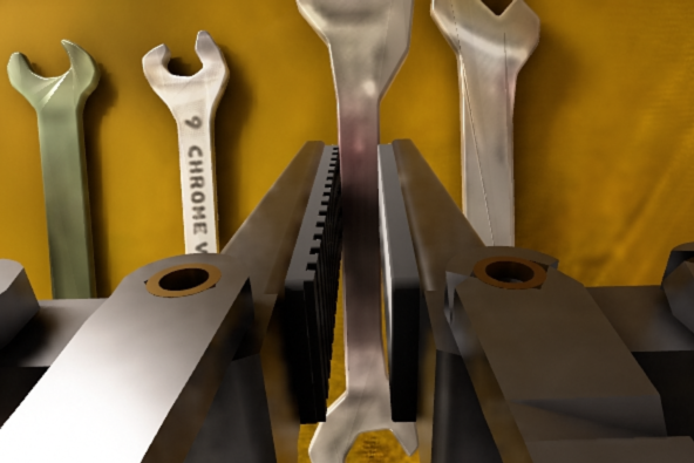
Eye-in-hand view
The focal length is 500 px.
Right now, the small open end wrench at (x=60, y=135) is nine centimetres from the gripper tips.
